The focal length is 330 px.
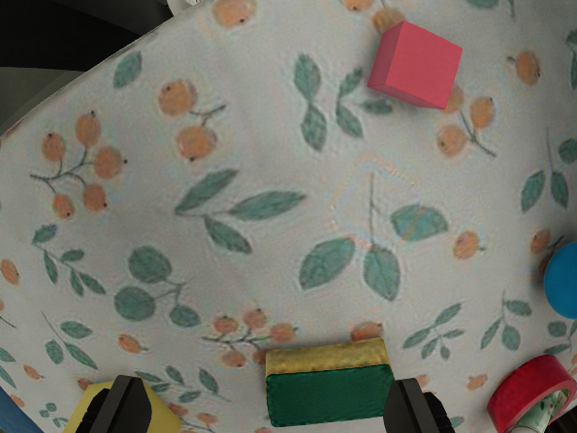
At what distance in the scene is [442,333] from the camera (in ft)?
0.787

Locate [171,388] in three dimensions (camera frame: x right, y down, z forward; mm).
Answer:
(-101, 151, 252)

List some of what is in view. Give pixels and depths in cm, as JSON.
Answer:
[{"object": "red tape roll", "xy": [527, 377], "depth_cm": 24.6}, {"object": "pink cube", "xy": [401, 57], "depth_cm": 13.9}]

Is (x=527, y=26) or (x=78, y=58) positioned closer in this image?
(x=527, y=26)

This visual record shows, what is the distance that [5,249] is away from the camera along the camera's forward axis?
205mm

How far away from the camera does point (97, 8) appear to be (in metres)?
0.331

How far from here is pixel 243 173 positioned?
193 mm

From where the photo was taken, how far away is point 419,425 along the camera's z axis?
7.4cm

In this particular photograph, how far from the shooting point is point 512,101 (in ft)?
0.589

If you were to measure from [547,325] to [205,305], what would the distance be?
12.45 inches

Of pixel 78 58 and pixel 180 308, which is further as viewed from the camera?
pixel 78 58

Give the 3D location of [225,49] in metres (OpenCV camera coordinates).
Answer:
(-0.034, -0.092, 0.167)

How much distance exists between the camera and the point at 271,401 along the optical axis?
0.219 m

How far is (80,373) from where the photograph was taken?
251 millimetres

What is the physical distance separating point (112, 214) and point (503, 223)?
0.272 meters

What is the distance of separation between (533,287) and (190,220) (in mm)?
280

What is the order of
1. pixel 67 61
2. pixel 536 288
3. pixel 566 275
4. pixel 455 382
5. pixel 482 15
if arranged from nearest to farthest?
1. pixel 482 15
2. pixel 566 275
3. pixel 536 288
4. pixel 455 382
5. pixel 67 61

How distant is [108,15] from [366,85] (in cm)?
40.3
